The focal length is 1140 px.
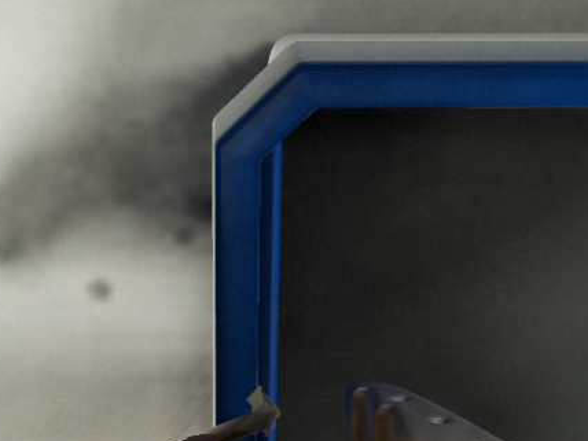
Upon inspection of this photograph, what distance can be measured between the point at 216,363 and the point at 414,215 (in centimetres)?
6.2

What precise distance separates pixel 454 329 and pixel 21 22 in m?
0.091

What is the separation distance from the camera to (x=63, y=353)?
0.667 ft

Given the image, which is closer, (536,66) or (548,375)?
(536,66)

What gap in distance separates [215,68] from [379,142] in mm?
30

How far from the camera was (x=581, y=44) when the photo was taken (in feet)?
0.456

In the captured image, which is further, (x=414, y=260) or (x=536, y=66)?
(x=414, y=260)

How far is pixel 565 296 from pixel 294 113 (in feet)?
0.292

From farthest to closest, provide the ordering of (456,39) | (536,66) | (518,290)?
1. (518,290)
2. (456,39)
3. (536,66)

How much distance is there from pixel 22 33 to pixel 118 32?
0.051ft

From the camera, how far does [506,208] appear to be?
19.5 centimetres

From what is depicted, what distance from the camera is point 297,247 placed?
19.5 cm

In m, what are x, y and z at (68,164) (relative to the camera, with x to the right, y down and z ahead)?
(-0.038, -0.009, 0.189)

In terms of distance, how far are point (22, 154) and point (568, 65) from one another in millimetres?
96

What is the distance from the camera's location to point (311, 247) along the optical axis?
0.195 meters

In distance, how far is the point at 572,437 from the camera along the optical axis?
214mm

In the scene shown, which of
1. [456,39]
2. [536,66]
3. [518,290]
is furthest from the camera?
[518,290]

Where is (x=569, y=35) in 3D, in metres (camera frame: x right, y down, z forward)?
(0.044, -0.029, 0.183)

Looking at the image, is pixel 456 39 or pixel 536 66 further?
pixel 456 39

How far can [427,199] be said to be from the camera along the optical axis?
0.193 m

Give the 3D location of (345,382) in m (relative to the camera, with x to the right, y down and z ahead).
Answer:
(0.009, 0.029, 0.206)

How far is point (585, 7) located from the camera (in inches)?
7.31

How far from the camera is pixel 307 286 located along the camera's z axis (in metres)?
0.198
